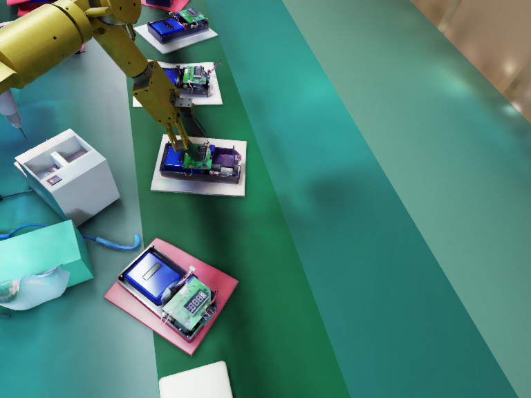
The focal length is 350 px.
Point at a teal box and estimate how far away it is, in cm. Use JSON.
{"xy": [37, 259], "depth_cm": 64.8}
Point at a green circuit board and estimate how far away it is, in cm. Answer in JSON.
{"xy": [184, 305], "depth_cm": 66.3}
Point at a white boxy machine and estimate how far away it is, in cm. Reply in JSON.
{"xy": [75, 166], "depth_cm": 71.6}
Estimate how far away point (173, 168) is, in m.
0.884
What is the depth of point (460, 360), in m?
0.727
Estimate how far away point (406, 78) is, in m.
1.832
